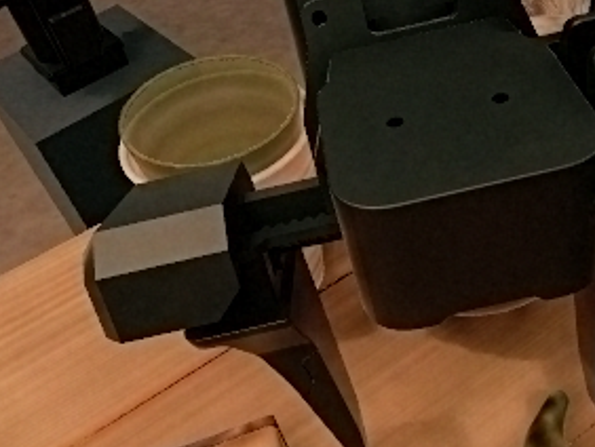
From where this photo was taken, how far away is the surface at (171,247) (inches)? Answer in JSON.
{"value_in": 7.0}
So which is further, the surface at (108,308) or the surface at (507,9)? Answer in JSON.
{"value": "surface at (108,308)"}
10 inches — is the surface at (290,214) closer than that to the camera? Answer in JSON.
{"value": true}
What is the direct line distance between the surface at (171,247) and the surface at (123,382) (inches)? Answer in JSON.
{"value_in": 8.7}
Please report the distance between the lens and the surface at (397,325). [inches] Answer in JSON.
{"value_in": 5.2}
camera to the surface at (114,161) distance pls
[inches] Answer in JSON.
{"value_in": 23.5}
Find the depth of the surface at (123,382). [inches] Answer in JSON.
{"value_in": 14.8}
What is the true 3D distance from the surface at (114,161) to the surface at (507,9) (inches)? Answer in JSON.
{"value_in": 19.0}
